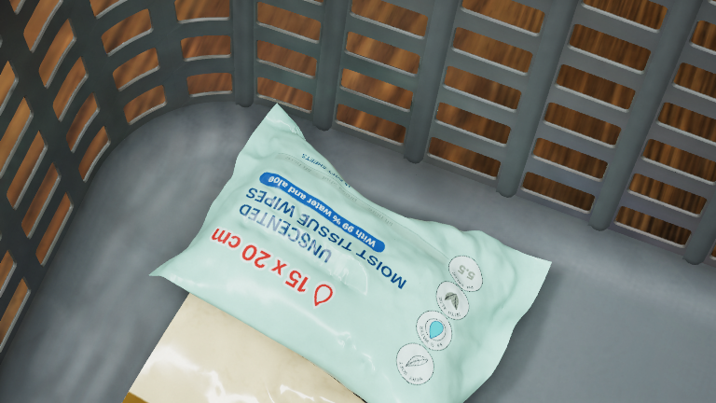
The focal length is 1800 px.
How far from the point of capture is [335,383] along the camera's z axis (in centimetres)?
62.0

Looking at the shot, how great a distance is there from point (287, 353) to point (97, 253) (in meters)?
0.086

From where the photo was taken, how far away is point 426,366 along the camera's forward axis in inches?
24.03

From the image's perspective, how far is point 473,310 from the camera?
0.630 meters

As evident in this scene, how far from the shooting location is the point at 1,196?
22.63 inches

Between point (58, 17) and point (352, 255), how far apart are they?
12.8cm

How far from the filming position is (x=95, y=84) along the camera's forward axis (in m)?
0.618

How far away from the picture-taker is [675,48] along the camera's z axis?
55.1cm

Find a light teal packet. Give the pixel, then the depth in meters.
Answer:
(333, 270), 0.616 meters

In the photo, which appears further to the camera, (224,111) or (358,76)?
(358,76)

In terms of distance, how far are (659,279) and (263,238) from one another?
0.489 ft

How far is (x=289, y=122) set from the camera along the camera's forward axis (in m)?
0.659

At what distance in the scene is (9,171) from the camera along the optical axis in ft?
1.886

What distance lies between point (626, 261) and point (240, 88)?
6.08 inches

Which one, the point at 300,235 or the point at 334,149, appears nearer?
the point at 300,235

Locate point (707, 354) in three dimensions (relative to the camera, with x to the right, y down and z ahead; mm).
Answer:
(126, 55, 649)

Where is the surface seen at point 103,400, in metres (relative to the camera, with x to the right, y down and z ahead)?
(-0.090, 0.070, 0.632)

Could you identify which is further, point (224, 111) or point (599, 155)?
point (224, 111)
